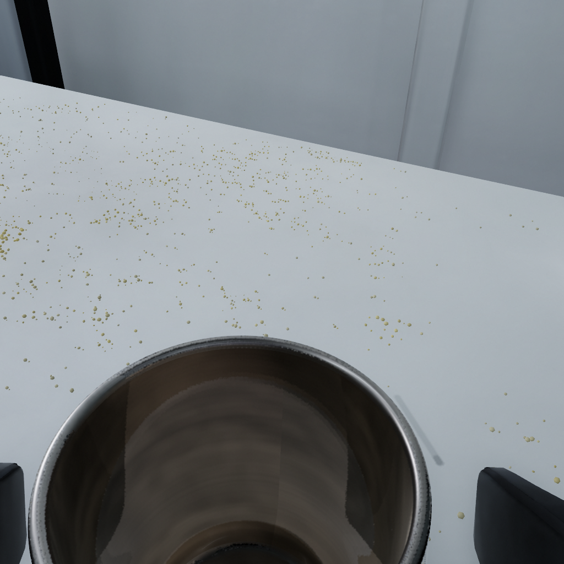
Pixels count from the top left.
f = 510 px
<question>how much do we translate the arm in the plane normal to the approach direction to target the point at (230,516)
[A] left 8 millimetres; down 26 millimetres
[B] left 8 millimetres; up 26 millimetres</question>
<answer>A</answer>
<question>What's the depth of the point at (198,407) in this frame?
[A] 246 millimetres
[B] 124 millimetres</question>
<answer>B</answer>
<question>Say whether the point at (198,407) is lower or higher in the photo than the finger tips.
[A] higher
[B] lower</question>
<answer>A</answer>
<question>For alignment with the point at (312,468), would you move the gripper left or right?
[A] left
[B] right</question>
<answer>B</answer>
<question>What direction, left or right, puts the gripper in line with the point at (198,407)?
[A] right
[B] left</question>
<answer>B</answer>
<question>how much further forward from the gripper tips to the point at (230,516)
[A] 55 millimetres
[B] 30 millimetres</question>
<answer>B</answer>
